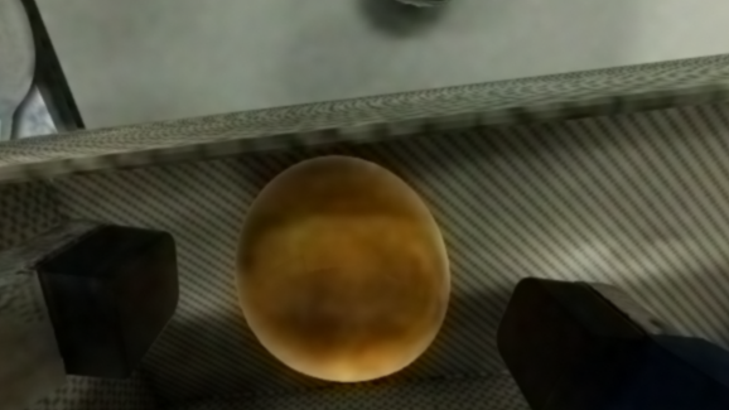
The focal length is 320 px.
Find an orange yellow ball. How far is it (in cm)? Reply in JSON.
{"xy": [304, 278], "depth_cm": 5.2}
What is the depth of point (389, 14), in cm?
16.6
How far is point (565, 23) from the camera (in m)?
0.169
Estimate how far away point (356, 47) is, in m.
0.172
